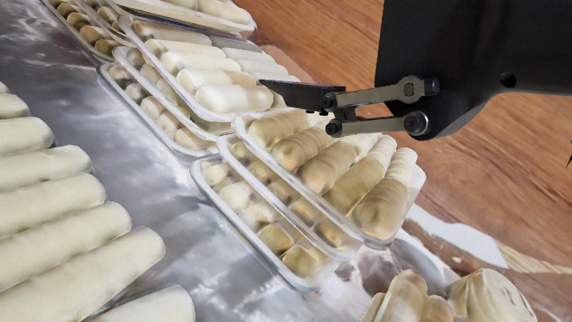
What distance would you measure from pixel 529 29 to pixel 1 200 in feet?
0.760

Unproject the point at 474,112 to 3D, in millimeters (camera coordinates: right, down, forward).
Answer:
(75, -19, 136)

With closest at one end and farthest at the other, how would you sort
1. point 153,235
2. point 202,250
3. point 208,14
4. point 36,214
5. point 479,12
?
point 479,12 < point 36,214 < point 153,235 < point 202,250 < point 208,14

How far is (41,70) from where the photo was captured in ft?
1.001

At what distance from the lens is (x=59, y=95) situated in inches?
11.50

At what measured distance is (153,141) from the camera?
310mm

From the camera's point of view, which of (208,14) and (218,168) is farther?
(208,14)

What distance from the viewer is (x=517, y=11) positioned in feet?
0.328

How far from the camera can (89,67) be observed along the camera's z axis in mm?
351

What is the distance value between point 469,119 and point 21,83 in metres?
0.327

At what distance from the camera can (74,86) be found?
0.312 metres

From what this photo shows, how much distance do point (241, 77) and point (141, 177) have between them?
0.125 metres

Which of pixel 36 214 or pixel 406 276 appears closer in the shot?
pixel 36 214

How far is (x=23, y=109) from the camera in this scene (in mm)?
230

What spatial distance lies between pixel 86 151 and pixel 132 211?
0.064 metres

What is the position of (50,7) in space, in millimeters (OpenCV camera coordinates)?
(-249, -162, 359)

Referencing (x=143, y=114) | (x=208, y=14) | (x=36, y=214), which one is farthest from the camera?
(x=208, y=14)

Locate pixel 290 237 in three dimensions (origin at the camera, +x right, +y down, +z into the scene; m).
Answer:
(0.004, 0.060, 0.266)

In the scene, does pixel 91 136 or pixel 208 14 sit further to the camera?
pixel 208 14

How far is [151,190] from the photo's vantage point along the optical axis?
0.261 meters

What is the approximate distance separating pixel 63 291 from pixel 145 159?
0.489ft

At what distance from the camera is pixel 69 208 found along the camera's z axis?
7.57 inches

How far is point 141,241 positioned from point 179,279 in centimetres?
3.8
